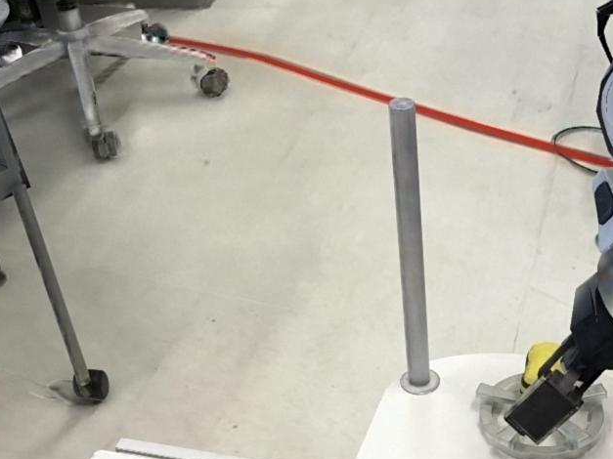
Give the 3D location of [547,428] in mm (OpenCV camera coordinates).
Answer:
(171, 141, 836)

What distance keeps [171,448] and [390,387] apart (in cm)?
62.9

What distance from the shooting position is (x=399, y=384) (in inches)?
52.32

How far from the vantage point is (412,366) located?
4.272ft

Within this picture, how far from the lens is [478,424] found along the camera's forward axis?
1262 mm

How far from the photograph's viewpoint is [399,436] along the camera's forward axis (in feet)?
4.134

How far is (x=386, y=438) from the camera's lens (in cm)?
126.0

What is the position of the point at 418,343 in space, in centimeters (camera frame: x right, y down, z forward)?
(12.1, 12.3, 128.0)

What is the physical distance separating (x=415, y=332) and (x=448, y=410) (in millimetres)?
95

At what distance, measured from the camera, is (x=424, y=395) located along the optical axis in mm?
1310

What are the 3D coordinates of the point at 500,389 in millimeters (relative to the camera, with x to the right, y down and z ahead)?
(207, 171, 1266)

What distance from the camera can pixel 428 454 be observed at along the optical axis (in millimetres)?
1232

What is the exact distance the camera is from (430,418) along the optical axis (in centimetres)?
127.7

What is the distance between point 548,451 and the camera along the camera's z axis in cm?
120.0
